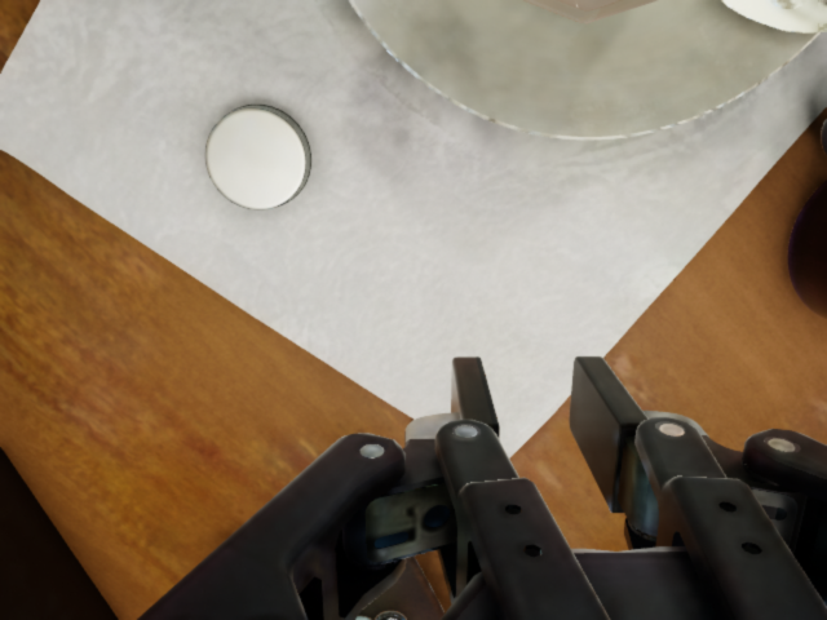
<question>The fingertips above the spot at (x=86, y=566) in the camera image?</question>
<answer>yes</answer>
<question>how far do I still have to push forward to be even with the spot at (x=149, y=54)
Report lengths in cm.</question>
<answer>13.1 centimeters</answer>
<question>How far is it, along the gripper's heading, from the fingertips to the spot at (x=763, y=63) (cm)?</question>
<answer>10.7 centimeters</answer>
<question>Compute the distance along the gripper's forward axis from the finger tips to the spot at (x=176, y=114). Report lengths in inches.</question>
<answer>5.2 inches</answer>
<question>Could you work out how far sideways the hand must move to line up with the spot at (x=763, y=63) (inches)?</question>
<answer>4.2 inches right</answer>
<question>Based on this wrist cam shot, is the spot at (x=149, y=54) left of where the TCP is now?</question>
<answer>yes</answer>
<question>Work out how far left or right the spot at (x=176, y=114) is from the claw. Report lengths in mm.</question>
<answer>126 millimeters left</answer>
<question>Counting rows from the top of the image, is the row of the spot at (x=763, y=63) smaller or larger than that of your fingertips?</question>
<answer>smaller</answer>
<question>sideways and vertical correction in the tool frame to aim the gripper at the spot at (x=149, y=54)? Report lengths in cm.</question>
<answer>13.4 centimeters left, 8.7 centimeters up</answer>
